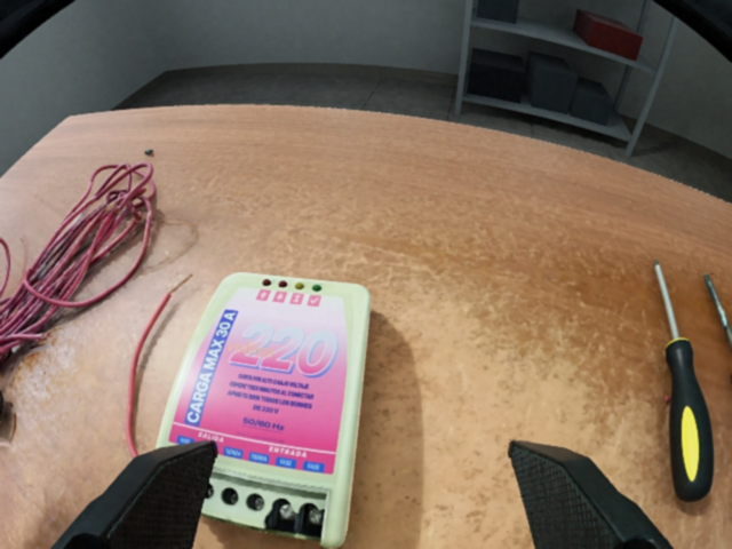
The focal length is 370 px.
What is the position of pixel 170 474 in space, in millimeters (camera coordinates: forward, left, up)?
(66, 43, -44)

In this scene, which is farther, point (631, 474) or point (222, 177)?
point (222, 177)

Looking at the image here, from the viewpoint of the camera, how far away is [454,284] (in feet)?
0.674

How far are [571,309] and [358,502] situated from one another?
154 mm

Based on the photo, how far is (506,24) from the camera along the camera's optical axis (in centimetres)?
141.4

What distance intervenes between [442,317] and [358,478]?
0.092 metres

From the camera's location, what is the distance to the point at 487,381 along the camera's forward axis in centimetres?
16.8

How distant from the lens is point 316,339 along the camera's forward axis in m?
0.143

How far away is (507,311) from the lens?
0.632 ft

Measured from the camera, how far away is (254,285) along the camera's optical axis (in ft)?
0.545

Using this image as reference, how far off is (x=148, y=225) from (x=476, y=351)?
229 mm

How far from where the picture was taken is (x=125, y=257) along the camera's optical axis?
226mm

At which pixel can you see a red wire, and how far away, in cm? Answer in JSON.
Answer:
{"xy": [129, 402], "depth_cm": 15.7}

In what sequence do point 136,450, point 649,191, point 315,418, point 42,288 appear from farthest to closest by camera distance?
point 649,191, point 42,288, point 136,450, point 315,418

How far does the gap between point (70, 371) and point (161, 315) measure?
2.87 inches

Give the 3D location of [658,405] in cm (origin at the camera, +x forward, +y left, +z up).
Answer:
(15.0, -15.9, -7.1)

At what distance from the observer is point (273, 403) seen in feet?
0.405

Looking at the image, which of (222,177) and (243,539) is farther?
(222,177)
